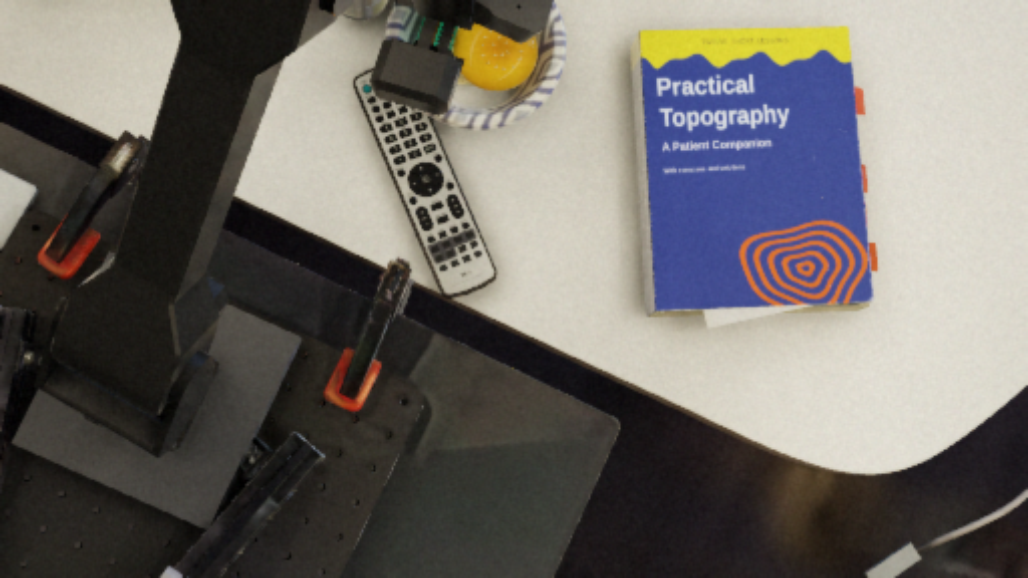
What's the actual width of the blue book seen at <727, 153>? No need to be exact. Don't use digits.
nineteen centimetres
Please tell me the depth of the remote control as seen from the camera. No need to be exact. Don't use digits.
ninety-seven centimetres
Give me the depth of the blue book seen at <727, 153>. No need to be exact. Don't use digits.
ninety-eight centimetres
Q: distance between the remote control seen at <434, 195> and the blue book seen at <727, 153>? No need to be exact. Don't use digits.
twenty-five centimetres
